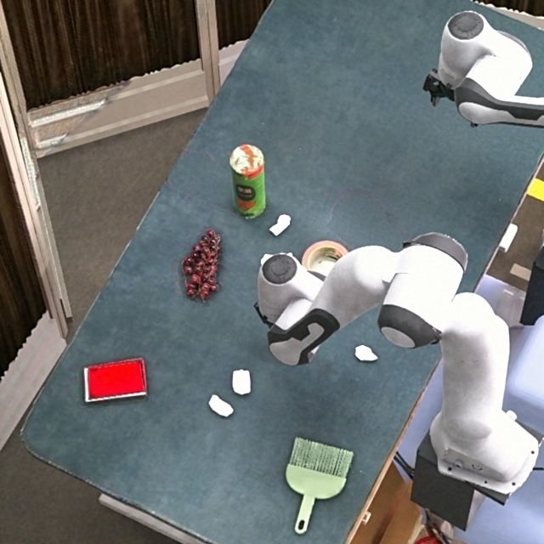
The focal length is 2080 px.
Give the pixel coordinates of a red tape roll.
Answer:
(323, 247)

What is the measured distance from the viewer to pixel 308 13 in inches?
186.16

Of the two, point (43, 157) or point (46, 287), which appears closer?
point (46, 287)

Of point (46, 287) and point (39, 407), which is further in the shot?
point (46, 287)

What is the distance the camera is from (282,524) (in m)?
4.222

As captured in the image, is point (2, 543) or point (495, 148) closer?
point (495, 148)

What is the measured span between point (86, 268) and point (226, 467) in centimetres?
112.6

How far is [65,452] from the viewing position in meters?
4.295

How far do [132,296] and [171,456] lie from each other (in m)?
0.373

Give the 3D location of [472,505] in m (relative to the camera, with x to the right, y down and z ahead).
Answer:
(0.425, 0.495, 4.408)

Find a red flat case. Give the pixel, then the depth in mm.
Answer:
(114, 376), 4351 mm

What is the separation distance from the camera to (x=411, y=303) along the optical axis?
12.020 feet

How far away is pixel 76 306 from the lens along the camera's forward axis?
5.210 meters

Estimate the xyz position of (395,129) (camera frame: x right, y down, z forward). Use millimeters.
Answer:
(274, -315, 4599)

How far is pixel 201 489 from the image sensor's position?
13.967 feet

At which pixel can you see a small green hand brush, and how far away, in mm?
(334, 484), 4241 mm

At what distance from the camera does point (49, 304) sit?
4.917m

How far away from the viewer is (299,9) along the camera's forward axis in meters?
4.733

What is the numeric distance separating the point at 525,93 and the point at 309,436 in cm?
94.6

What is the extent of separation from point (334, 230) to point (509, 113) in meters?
0.691
